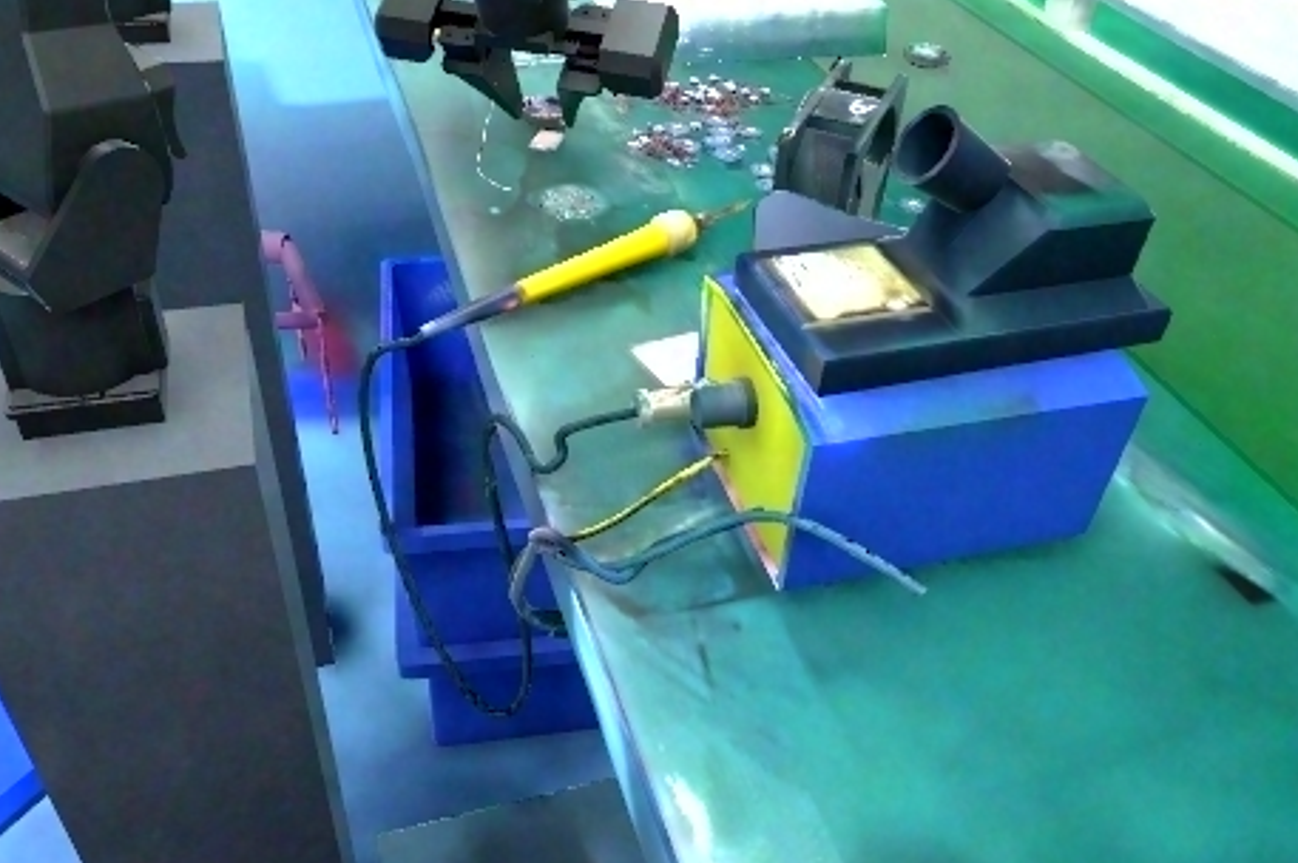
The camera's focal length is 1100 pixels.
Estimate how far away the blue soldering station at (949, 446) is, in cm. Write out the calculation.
Physical size ≈ 20.1 cm
Opposite edges: (662, 389), (1110, 479)
Size in the image = √((1110 − 662)² + (479 − 389)²) = 457 px
Distance = focal length × physical size / size in the image = 1100 × 20.1 / 457 = 48.4 cm
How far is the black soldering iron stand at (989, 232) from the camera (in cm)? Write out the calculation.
Physical size ≈ 16.7 cm
Opposite edges: (733, 276), (1149, 206)
Size in the image = √((1149 − 733)² + (276 − 206)²) = 422 px
Distance = focal length × physical size / size in the image = 1100 × 16.7 / 422 = 43.5 cm
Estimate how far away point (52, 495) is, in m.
0.48
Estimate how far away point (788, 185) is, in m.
0.56
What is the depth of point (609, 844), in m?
0.63
